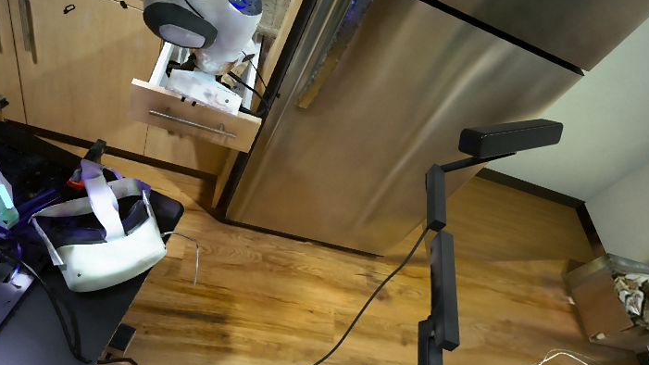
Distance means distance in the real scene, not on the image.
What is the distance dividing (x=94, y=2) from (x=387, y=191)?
1.087m

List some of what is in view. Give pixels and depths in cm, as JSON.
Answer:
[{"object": "white vr headset", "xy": [98, 262], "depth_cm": 69.8}]

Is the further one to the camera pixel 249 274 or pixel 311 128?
pixel 249 274

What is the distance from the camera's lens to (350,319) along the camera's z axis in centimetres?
177.8

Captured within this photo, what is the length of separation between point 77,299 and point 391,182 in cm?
106.7

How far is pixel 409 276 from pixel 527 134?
158.7cm

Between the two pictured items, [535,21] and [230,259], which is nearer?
[535,21]

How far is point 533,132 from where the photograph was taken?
0.549m

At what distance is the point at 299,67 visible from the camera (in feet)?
3.826

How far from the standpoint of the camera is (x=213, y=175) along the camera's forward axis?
1915mm

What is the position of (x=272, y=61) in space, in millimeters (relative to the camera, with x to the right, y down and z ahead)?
(-149, -346, 1242)

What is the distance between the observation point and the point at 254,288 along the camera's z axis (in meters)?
1.684

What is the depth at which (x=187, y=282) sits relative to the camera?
1593 mm

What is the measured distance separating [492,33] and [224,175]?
1.043 metres

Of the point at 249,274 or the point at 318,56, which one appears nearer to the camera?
the point at 318,56

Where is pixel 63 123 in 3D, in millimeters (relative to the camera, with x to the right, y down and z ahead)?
(-949, -213, 1578)

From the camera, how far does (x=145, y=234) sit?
76.4 centimetres

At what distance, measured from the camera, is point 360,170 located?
149.8 centimetres
